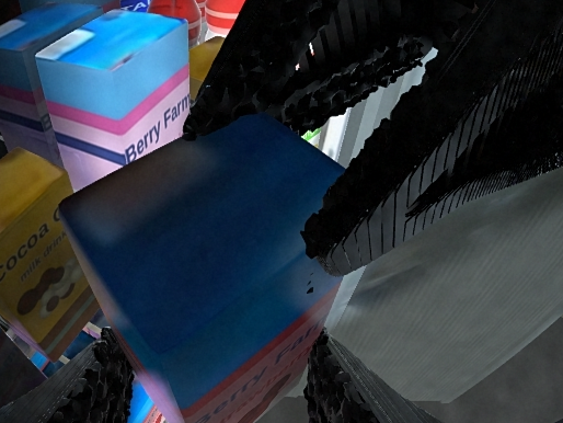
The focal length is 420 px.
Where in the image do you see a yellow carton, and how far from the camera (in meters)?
[21,229], 0.117 meters

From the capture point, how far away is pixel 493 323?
2.569 ft

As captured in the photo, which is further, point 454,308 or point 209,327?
point 454,308

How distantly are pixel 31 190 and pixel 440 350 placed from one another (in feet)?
3.077

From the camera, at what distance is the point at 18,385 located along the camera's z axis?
12.4 cm

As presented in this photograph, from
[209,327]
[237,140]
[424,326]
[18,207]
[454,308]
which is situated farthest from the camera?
[424,326]

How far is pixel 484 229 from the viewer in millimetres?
574

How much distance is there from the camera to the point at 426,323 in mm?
783

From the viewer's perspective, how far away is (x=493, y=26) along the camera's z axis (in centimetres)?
4.3

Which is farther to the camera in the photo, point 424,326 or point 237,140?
point 424,326

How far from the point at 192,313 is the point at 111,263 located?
12 millimetres

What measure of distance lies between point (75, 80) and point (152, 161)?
0.280 ft

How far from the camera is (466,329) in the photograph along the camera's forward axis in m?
0.800

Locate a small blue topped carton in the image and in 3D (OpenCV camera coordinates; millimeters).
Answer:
(226, 290), at (-6, 9, 46)

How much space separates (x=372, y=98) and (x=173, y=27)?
333 mm

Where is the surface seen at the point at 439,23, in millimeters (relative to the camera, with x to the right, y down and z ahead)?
(44, -51, 101)

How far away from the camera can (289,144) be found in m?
0.065

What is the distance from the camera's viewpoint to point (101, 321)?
0.259 meters

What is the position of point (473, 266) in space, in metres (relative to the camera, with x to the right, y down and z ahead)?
(0.323, 0.088, 0.641)
